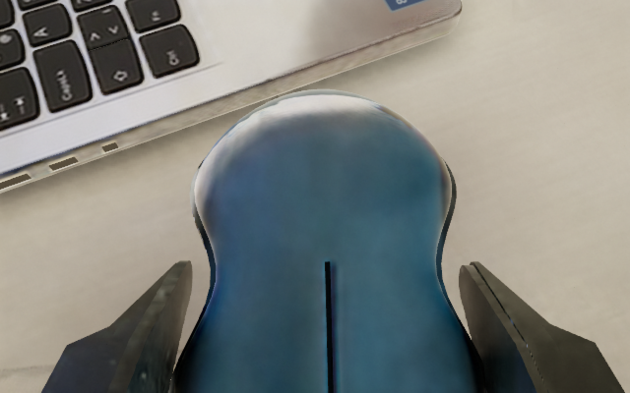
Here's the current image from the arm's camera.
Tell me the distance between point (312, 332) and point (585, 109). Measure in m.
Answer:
approximately 0.167 metres
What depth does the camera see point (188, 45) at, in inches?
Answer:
approximately 8.4 inches
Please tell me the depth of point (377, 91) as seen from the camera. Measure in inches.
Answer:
approximately 8.8 inches
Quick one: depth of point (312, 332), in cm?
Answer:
approximately 10.1 centimetres
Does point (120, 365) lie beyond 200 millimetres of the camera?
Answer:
no
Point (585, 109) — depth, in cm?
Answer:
approximately 22.1 centimetres
